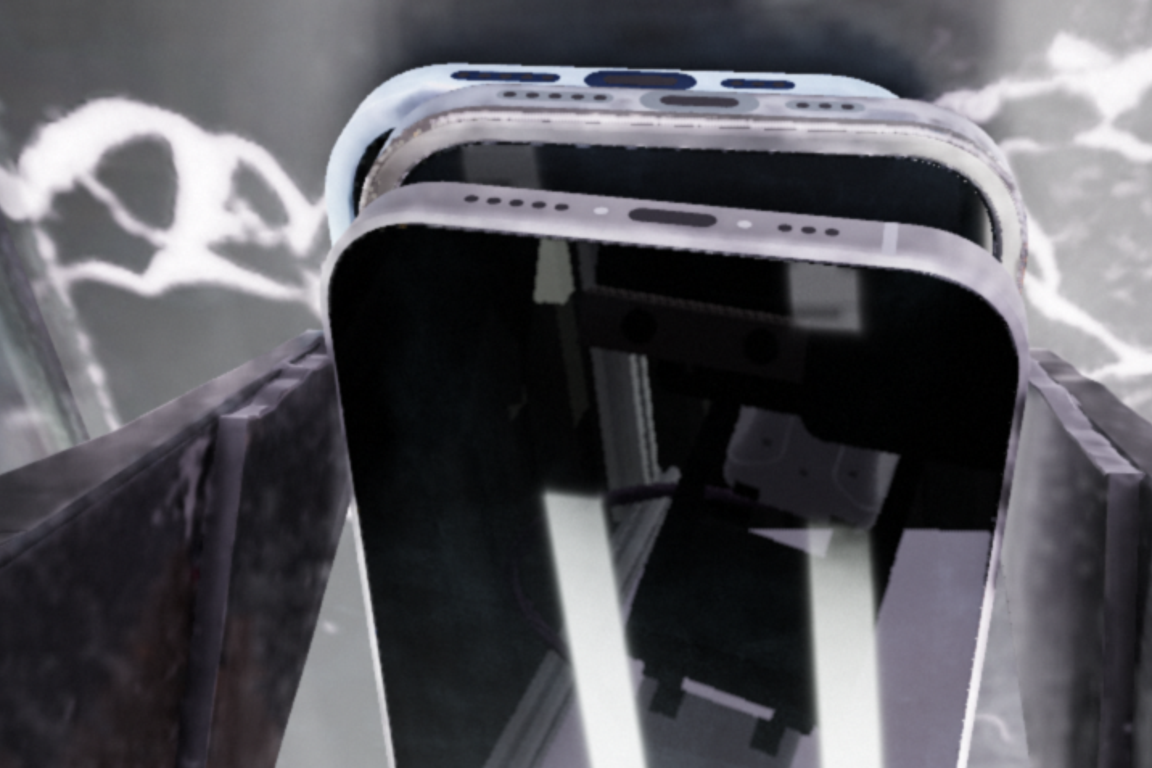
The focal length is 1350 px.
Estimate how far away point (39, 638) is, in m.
0.090
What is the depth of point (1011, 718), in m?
0.227
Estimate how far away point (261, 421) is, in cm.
12.0
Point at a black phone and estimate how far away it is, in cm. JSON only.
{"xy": [563, 377], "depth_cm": 13.6}
